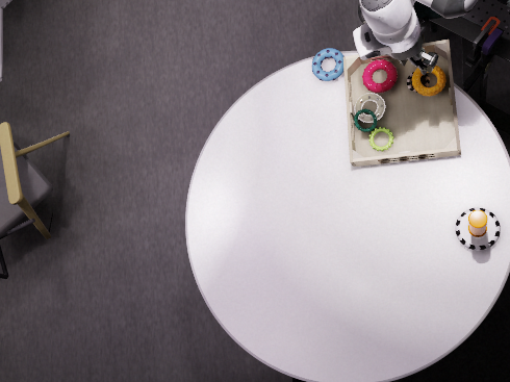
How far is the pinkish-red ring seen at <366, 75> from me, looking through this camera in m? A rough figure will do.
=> The pinkish-red ring seen at <366, 75> sits about 1.6m away.
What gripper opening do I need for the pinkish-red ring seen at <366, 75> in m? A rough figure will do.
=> Just about 0.1m.
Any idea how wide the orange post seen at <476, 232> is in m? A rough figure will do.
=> About 0.1m.
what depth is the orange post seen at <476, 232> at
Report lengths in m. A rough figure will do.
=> The camera is 1.4m from the orange post seen at <476, 232>.
